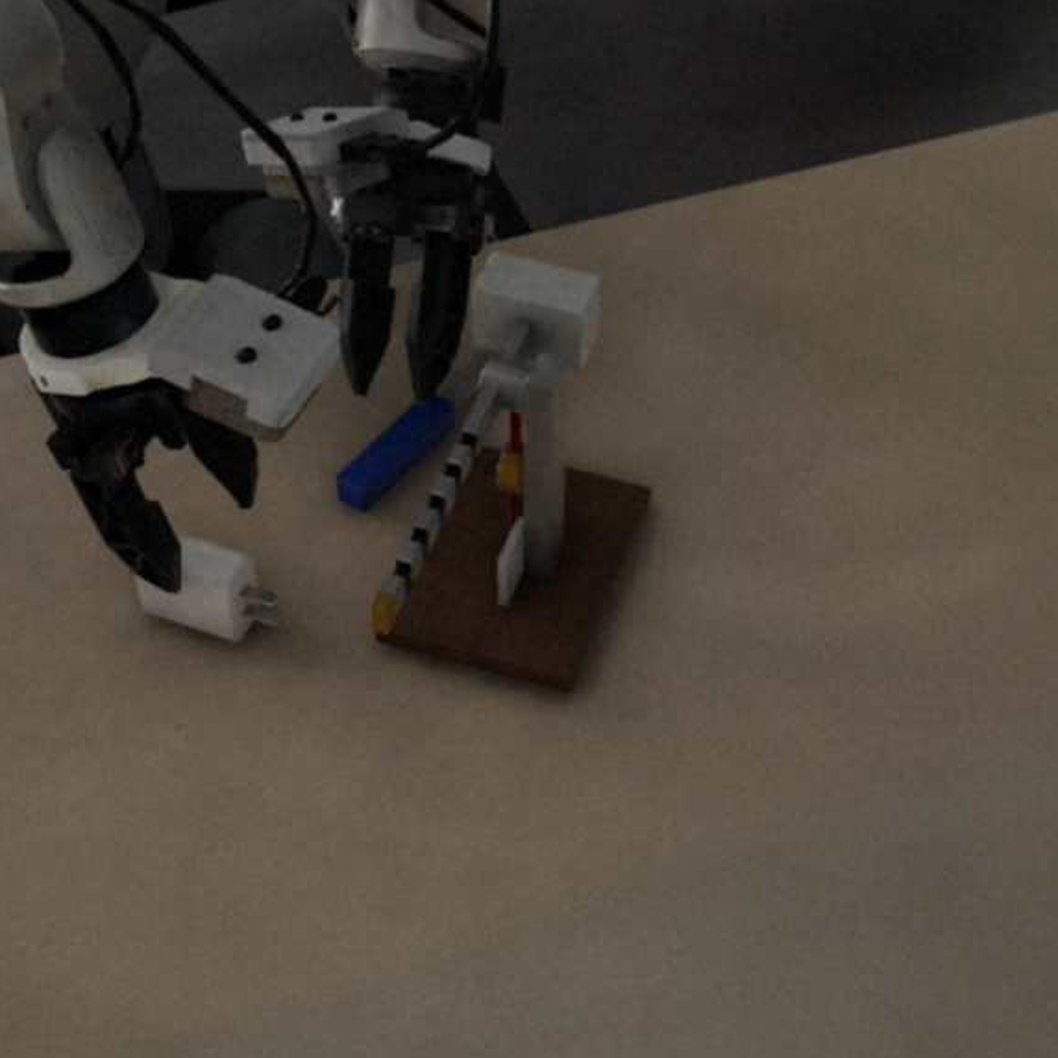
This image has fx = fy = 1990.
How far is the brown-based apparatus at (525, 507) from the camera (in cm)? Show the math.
True span ≈ 17.5 cm
Endpoints: (475, 667), (599, 275)
Span in the image = sqrt((599 - 475)^2 + (667 - 275)^2) = 411 px
Depth = focal length * true span / span in the image = 1990 * 17.5 / 411 = 84.7 cm
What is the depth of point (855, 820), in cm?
82.8
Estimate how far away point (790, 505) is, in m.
0.94
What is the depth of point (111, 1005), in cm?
75.2
